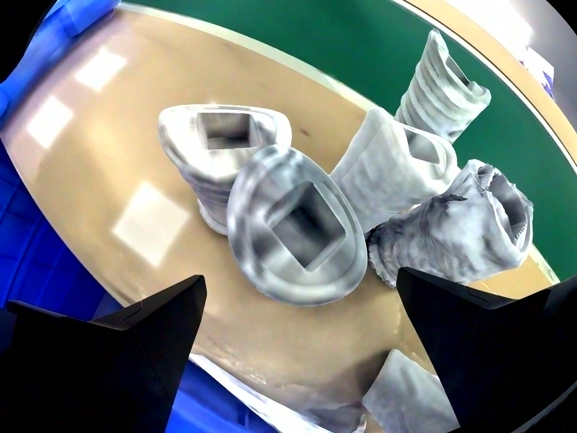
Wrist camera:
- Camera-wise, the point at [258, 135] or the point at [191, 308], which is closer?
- the point at [191, 308]
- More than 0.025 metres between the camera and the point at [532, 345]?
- yes
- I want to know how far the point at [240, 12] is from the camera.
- around 0.312 metres
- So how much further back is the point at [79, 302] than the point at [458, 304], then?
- around 0.609 metres
